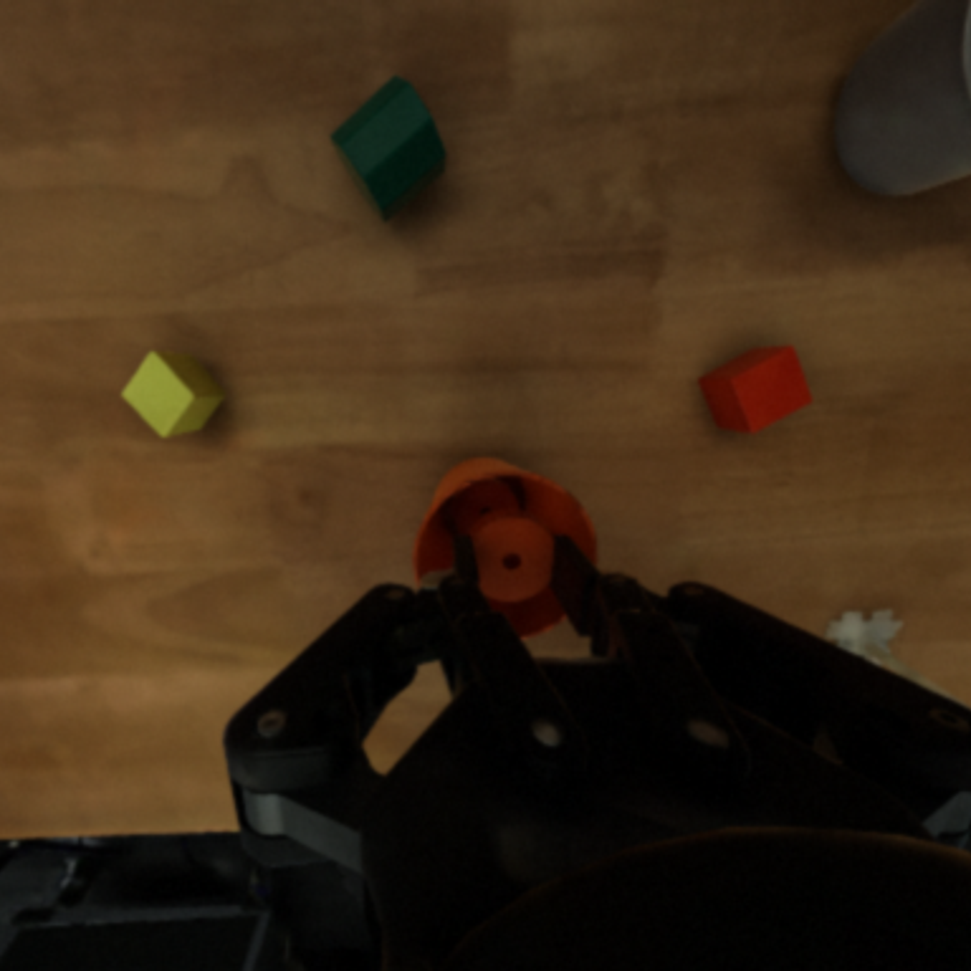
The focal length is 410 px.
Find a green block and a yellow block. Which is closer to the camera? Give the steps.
Green block: pixel (408, 155), depth ≈ 17.8 cm
Yellow block: pixel (160, 400), depth ≈ 20.3 cm
Comparison: 17.8 < 20.3
Answer: green block
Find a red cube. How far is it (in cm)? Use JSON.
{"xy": [772, 370], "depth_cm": 20.5}
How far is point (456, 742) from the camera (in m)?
0.071
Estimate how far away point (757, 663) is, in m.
0.098
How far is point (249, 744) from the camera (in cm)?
6.9
